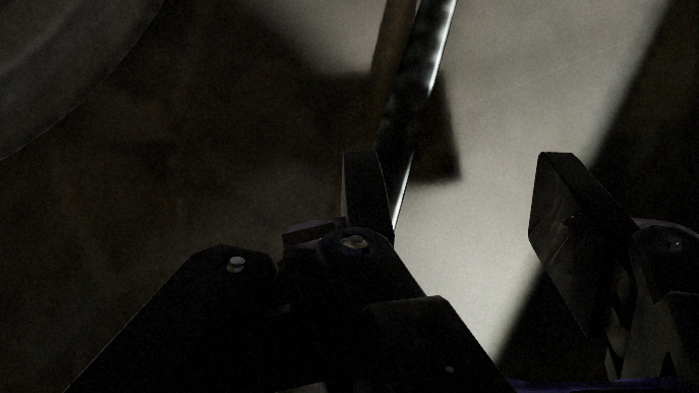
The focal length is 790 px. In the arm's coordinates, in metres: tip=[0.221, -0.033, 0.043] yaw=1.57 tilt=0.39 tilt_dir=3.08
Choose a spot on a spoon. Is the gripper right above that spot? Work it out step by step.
Spoon: pixel (395, 162)
Spot straight below the gripper: (419, 180)
Offset right in the image ≈ -0.008 m
Offset up in the image ≈ 0.005 m
Image right, in the arm's axes = (cos(yaw), sin(yaw)) = (cos(1.57), sin(1.57)) = (0.001, 1.000)
Image up, in the arm's axes = (-sin(yaw), cos(yaw)) = (-1.000, 0.001)
Move = offset right * image right + offset up * image up = -0.008 * (0.001, 1.000) + 0.005 * (-1.000, 0.001) = (-0.005, -0.008) m
Goal = tip + move = (0.221, -0.033) + (-0.005, -0.008) = (0.216, -0.041) m
Distance to move = sqrt((-0.005)^2 + (-0.008)^2) = 0.009 m
Lined up (within 0.02 m)? 0.009 < 0.02, so yes
